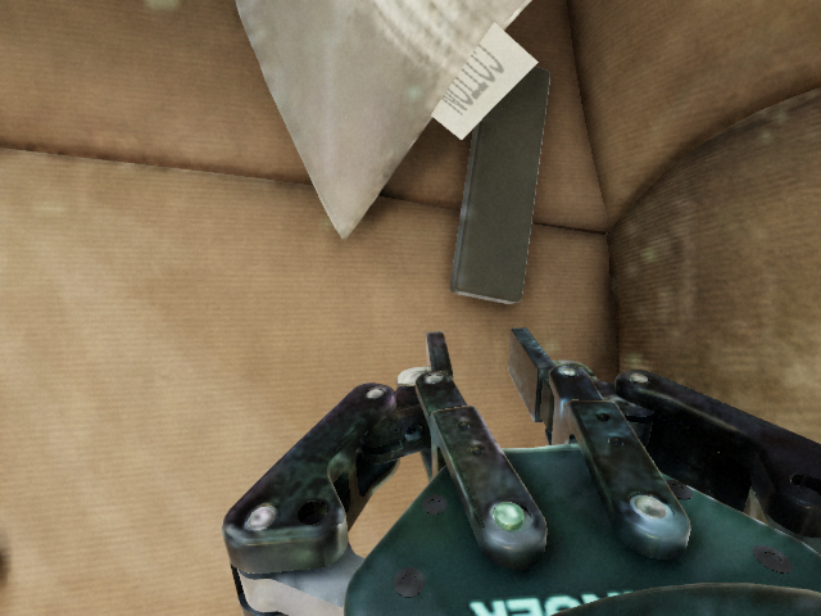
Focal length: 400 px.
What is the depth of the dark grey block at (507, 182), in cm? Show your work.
True size ≈ 4.3 cm
Edge pixels: (465, 176), (536, 186)
Apparent size = √((536 - 465)² + (186 - 176)²) = 72 px
Depth = focal length × true size / apparent size = 400 × 4.3 / 72 = 23.9 cm
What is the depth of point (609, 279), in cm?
27.1
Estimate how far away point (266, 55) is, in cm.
17.3
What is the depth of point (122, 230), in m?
0.205
